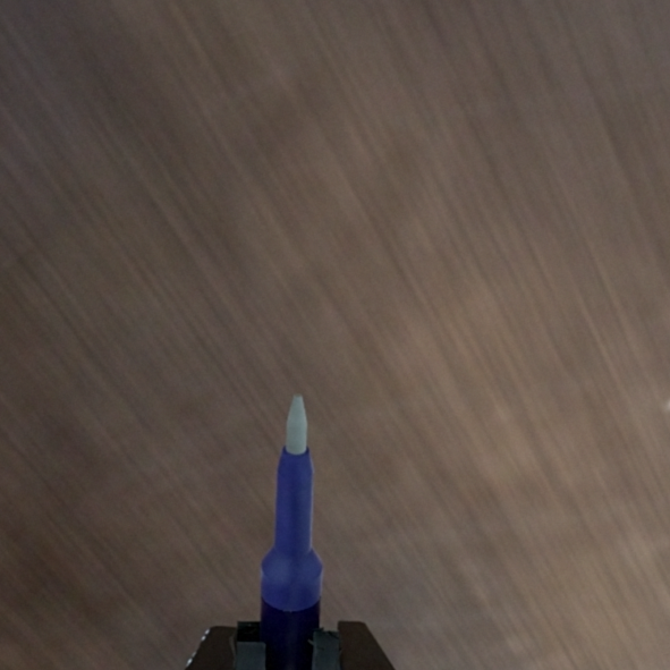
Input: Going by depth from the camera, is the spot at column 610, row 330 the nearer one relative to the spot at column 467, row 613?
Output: yes
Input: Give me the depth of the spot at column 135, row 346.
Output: The depth of the spot at column 135, row 346 is 20 cm.
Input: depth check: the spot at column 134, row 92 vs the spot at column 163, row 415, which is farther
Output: Of the spot at column 134, row 92 and the spot at column 163, row 415, the one sitting further away is the spot at column 163, row 415.
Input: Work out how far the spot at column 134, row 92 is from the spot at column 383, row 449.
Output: The vector from the spot at column 134, row 92 to the spot at column 383, row 449 has a length of 9 cm.
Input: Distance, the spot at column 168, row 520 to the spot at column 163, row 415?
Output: The Euclidean distance from the spot at column 168, row 520 to the spot at column 163, row 415 measures 3 cm.
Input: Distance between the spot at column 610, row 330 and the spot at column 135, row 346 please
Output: Measured point to point, the spot at column 610, row 330 and the spot at column 135, row 346 are 9 cm apart.
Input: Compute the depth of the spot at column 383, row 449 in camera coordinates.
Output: The distance between the camera and the spot at column 383, row 449 comes out to 22 cm.
